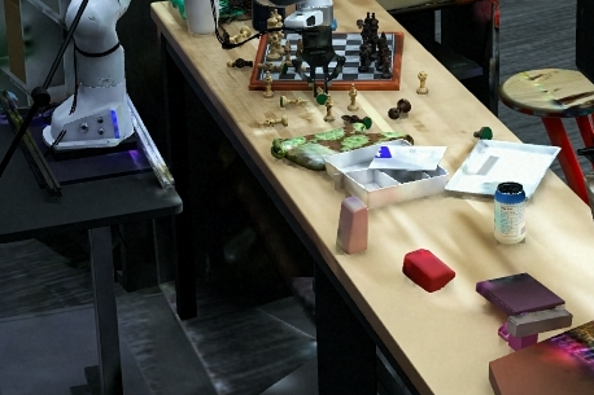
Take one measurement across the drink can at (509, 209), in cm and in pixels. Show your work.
True size ≈ 13.0 cm
Endpoints: (509, 181), (509, 243)
Size in the image = 243 - 181 = 62 px
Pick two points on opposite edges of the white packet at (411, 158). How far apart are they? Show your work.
True size ≈ 14.8 cm
Endpoints: (375, 157), (440, 159)
Size in the image = √((440 - 375)² + (159 - 157)²) = 65 px
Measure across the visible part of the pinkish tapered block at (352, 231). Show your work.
True size ≈ 11.8 cm
Endpoints: (352, 196), (352, 253)
Size in the image = 253 - 196 = 57 px
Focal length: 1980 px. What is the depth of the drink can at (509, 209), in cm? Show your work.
Depth = focal length × true size / size in the image = 1980 × 13.0 / 62 = 415.2 cm
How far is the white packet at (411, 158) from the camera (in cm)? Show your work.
Depth = focal length × true size / size in the image = 1980 × 14.8 / 65 = 450.8 cm
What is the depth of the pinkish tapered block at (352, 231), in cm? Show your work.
Depth = focal length × true size / size in the image = 1980 × 11.8 / 57 = 409.9 cm
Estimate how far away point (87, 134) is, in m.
4.852
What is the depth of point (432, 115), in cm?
479.5
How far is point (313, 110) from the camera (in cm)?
481.7
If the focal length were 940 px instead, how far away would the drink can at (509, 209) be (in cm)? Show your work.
Depth = focal length × true size / size in the image = 940 × 13.0 / 62 = 197.1 cm
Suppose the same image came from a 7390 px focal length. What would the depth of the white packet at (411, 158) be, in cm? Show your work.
Depth = focal length × true size / size in the image = 7390 × 14.8 / 65 = 1682.6 cm
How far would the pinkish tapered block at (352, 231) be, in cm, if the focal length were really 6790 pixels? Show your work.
Depth = focal length × true size / size in the image = 6790 × 11.8 / 57 = 1405.6 cm
